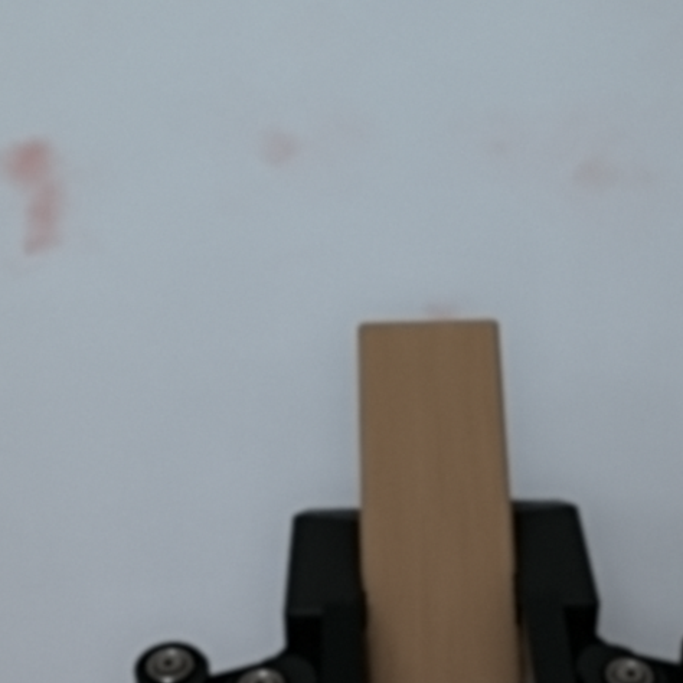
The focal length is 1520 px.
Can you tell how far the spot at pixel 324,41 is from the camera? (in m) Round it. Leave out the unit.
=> 0.26
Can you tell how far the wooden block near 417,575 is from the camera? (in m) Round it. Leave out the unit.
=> 0.16
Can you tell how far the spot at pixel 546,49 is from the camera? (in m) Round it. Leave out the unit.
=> 0.26
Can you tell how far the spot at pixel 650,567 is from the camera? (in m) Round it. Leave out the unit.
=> 0.22
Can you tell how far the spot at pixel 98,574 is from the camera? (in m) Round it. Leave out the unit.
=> 0.22
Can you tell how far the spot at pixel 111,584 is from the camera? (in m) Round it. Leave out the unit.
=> 0.22
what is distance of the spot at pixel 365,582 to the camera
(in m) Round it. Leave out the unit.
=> 0.16
